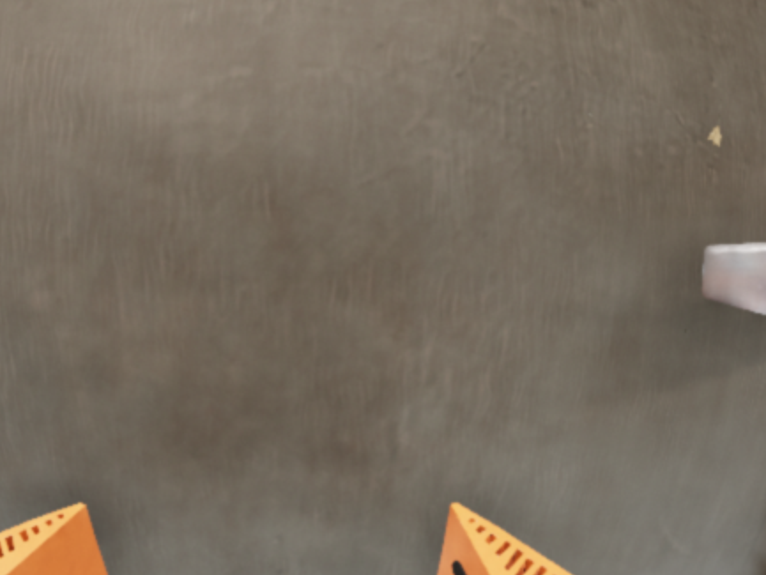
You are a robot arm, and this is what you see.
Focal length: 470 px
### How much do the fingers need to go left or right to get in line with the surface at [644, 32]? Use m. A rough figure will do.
0.10 to the right

